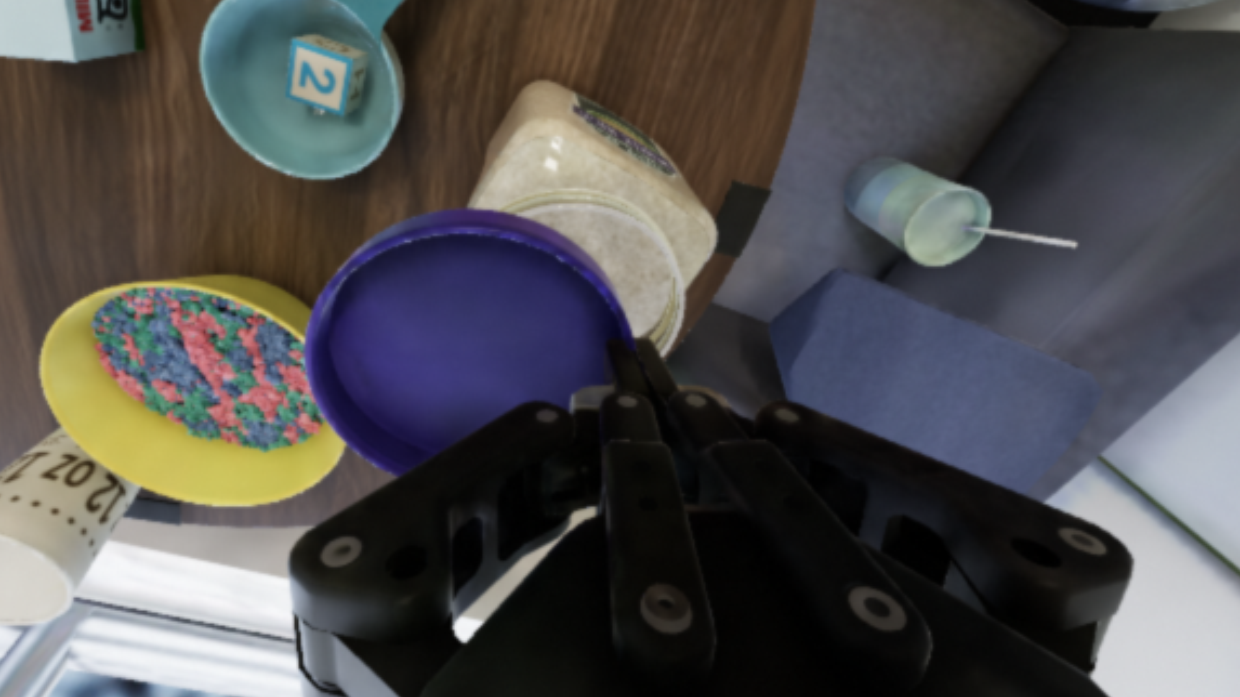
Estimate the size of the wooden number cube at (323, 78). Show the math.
True size: about 3.9 cm
Edges: (314, 108), (336, 41)
Size in the image = sqrt((336 - 314)^2 + (108 - 41)^2) = 71 px
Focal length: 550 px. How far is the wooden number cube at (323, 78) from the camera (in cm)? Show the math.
Distance from the camera = focal length * true size / size in the image = 550 * 3.9 / 71 = 30.2 cm
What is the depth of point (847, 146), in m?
1.07
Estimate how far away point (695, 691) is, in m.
0.06
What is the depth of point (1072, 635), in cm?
7.8
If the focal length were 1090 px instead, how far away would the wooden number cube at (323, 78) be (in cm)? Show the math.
Distance from the camera = focal length * true size / size in the image = 1090 * 3.9 / 71 = 59.9 cm
